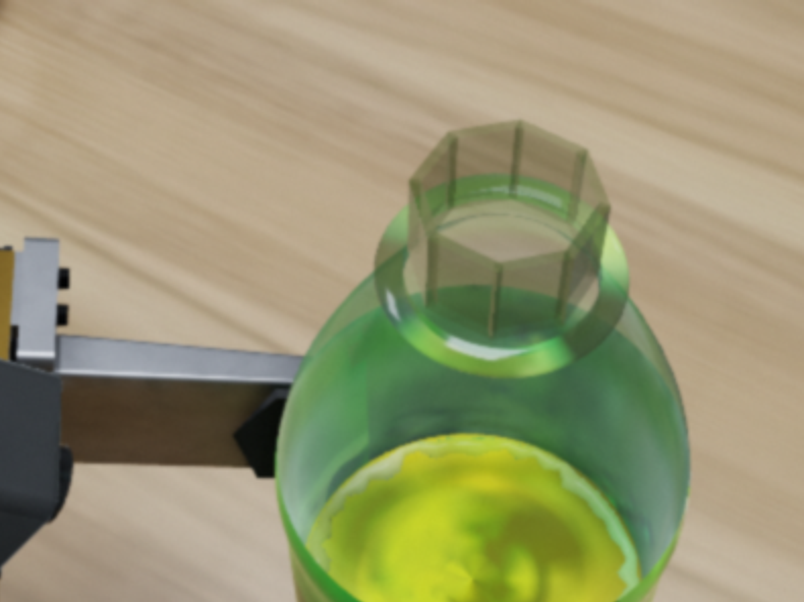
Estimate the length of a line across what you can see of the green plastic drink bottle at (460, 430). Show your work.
True size ≈ 5.8 cm
Edge pixels: (281, 421), (689, 442)
Size in the image = √((689 − 281)² + (442 − 421)²) = 409 px
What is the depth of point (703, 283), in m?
0.472
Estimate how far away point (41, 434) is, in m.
0.211
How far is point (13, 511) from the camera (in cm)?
20.4
